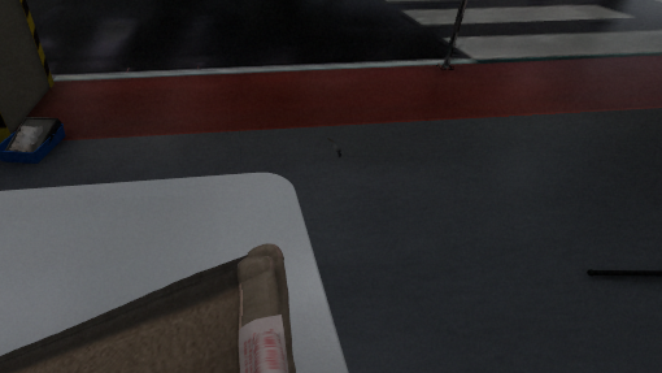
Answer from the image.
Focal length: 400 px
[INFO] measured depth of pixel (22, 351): 7.6 in
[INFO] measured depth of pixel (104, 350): 6.6 in
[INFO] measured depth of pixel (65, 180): 63.5 in
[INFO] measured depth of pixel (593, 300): 57.2 in
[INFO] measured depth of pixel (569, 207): 72.8 in
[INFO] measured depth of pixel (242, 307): 5.8 in
